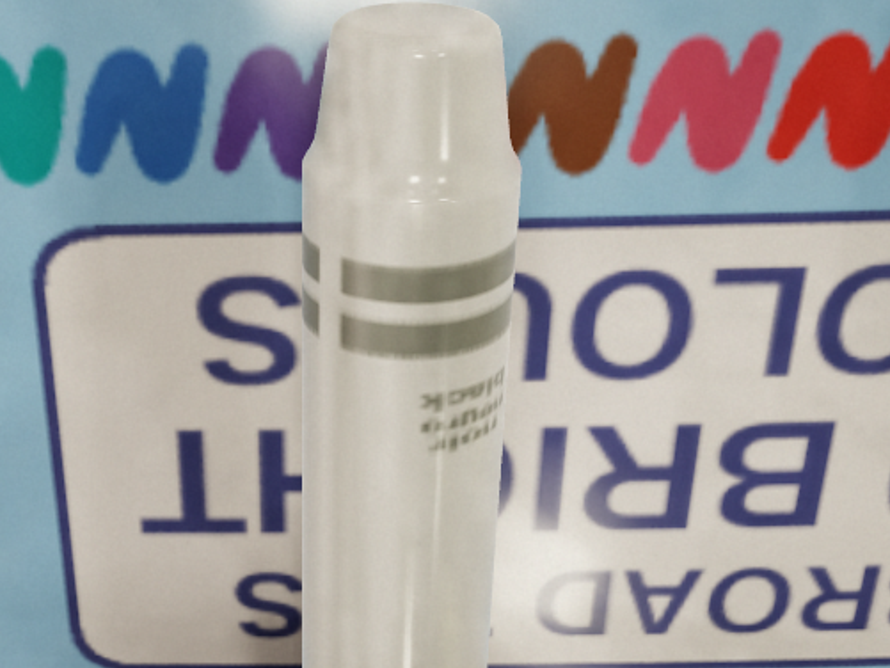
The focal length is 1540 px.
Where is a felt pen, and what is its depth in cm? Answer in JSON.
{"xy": [381, 453], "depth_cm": 10.3}
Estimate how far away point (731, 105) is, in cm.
12.9
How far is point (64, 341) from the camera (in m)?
0.140
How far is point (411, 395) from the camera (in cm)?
10.1
